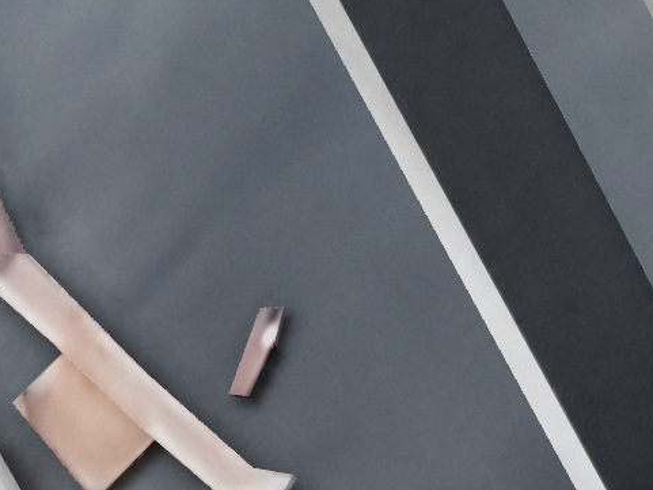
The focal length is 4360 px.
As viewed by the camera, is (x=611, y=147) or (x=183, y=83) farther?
(x=183, y=83)

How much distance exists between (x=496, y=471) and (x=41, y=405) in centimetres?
24.2

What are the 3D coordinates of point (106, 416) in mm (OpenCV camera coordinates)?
(-75, 58, 1478)

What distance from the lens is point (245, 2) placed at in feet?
5.290

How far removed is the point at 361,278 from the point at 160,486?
0.312ft

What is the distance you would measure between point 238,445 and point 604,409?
560 mm

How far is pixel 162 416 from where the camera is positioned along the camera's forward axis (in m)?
1.448

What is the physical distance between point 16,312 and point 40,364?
0.131ft

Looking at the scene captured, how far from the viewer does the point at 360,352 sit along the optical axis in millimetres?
1410

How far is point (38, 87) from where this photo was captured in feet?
5.484

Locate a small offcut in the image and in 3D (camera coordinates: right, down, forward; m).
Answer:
[264, 333], at (-0.021, 0.029, 1.449)

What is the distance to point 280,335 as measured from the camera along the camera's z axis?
4.746 ft

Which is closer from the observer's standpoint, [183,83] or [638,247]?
[638,247]

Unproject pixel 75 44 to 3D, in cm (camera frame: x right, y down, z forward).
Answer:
(-9.7, -7.7, 167.6)

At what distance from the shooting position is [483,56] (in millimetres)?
827

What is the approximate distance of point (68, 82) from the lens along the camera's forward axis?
1.659m

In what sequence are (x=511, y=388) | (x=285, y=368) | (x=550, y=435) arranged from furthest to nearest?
(x=285, y=368), (x=511, y=388), (x=550, y=435)

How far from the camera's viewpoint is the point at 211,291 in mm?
1493
